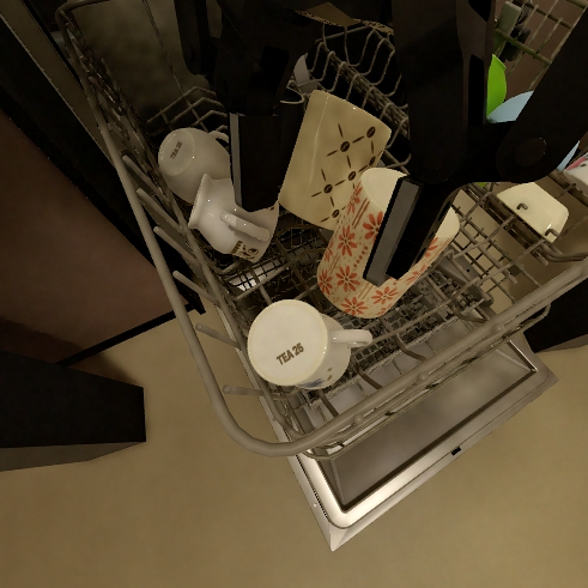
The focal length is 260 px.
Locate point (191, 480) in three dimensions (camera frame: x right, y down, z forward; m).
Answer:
(-0.239, 0.454, 0.609)

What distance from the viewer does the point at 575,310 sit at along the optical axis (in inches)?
21.95

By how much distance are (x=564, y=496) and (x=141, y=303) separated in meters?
1.111

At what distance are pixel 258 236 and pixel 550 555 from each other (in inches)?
34.71

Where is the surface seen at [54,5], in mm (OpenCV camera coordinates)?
(-302, -367, 405)

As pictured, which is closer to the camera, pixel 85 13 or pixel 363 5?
pixel 363 5

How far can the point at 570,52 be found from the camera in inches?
1.77

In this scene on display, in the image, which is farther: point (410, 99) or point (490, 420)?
point (490, 420)

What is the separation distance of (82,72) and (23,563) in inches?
36.31

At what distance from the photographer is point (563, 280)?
13.5cm

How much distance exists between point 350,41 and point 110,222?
680mm

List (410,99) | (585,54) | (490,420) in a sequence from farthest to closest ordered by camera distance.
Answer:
(490,420) → (410,99) → (585,54)

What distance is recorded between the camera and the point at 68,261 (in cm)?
52.0

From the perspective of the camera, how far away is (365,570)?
0.489 metres

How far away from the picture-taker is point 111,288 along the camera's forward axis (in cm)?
60.8

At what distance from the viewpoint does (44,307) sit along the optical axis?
1.876 ft

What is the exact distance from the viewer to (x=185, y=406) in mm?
697

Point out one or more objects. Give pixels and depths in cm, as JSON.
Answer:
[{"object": "white cup", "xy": [325, 349], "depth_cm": 15.2}, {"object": "cream bowl", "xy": [543, 218], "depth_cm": 23.7}, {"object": "dishwasher rack", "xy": [492, 328], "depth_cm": 12.5}]
